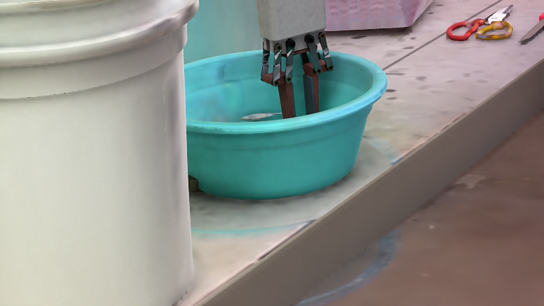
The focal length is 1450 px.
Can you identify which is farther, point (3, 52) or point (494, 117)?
point (494, 117)

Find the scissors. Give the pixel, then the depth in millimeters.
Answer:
[494, 19], 2383 millimeters

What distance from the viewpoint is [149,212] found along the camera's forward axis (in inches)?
56.36

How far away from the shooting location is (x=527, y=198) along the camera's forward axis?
188.4 cm

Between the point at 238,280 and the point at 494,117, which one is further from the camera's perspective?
the point at 494,117

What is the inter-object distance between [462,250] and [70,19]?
644 millimetres

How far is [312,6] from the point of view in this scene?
180.5cm

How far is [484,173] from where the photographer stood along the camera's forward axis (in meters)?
1.980

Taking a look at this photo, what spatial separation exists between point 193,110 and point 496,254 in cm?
44.4

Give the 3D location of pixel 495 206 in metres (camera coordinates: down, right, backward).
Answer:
(0.069, 0.288, -1.869)

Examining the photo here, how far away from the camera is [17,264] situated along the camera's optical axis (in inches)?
55.27

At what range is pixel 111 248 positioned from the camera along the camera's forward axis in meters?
1.414

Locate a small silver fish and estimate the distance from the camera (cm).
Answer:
(259, 117), 191.5 cm

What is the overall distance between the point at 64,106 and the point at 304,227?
40.7 centimetres

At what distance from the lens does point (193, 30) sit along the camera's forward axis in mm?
2033

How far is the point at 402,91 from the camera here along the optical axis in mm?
2090

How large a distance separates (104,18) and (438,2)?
129.2 cm

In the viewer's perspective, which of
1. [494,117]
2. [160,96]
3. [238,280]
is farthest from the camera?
[494,117]

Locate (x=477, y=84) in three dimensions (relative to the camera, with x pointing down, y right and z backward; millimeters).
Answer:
(-99, 297, -2093)
